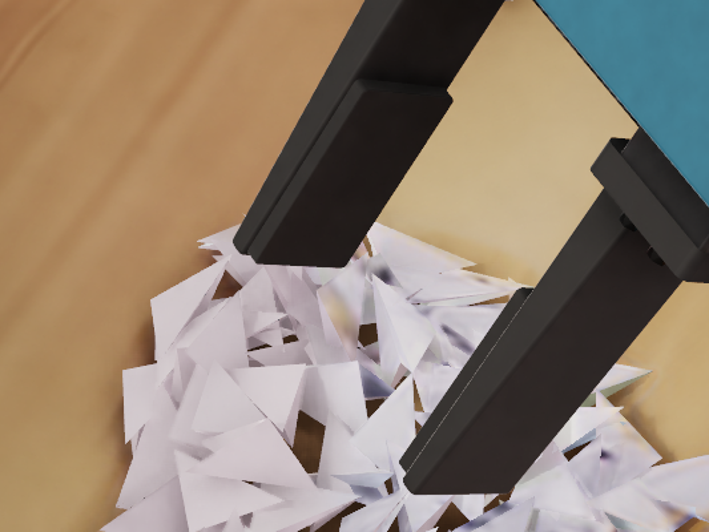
How far back from the lens is the point at 193,213?
A: 774 mm B: 1242 mm C: 482 mm D: 301 mm
-> A
how far between the loose white paper triangle near 703,483 and the point at 278,144
A: 137 mm B: 496 mm C: 72 mm D: 260 mm
-> A
What is the Euclidean distance between the point at 355,271 and the point at 164,212?
A: 56 mm B: 29 mm
-> A
What distance is the loose white paper triangle near 703,483 from the camera at?
A: 724 mm B: 5183 mm C: 2689 mm D: 1395 mm
-> A
